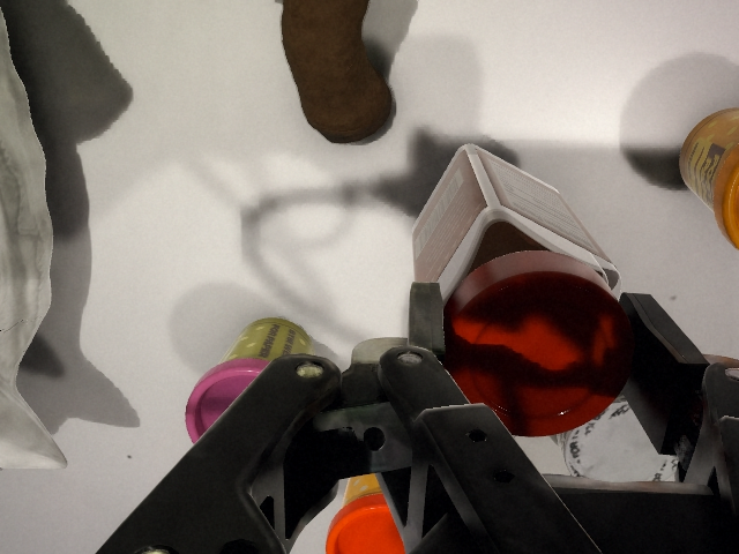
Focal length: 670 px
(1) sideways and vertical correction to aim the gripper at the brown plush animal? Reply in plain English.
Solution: 2.2 in to the left and 2.1 in up in the gripper's frame.
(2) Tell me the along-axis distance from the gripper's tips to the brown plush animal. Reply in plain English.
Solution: About 2.4 in.
